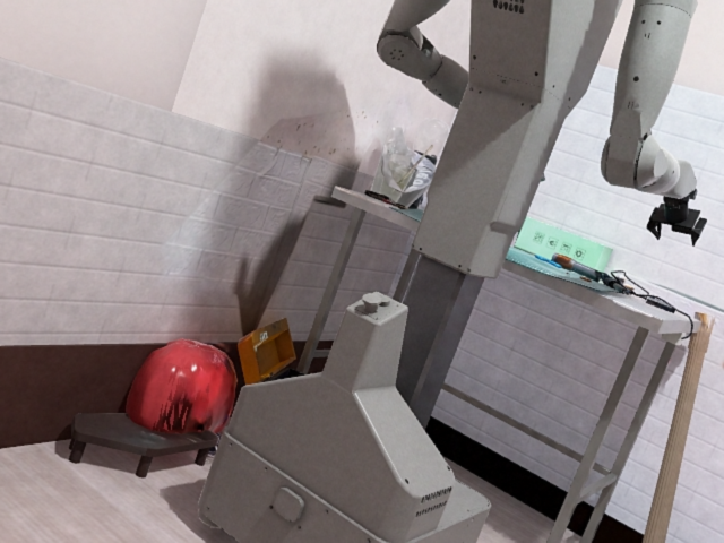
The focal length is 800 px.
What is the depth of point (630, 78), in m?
1.564
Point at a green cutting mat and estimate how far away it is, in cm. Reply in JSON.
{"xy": [533, 265], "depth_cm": 207.1}
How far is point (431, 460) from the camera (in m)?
1.647
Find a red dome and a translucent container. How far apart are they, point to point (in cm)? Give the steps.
Red dome: at (187, 371), depth ≈ 204.9 cm
Translucent container: at (402, 174), depth ≈ 249.6 cm
Offset across the image ≈ 80.2 cm
Depth offset = 249.6 - 204.9 = 44.7 cm
Straight-line distance = √(offset across the image² + depth offset²) = √(80.2² + 44.7²) = 91.8 cm
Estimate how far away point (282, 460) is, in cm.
166.9
